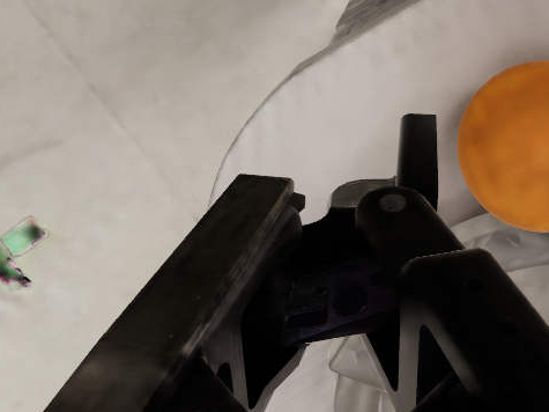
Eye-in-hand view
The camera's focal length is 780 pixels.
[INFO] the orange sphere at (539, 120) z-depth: 164 millimeters
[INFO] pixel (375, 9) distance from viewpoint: 284 millimeters
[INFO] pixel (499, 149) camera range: 168 millimeters
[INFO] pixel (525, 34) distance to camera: 192 millimeters
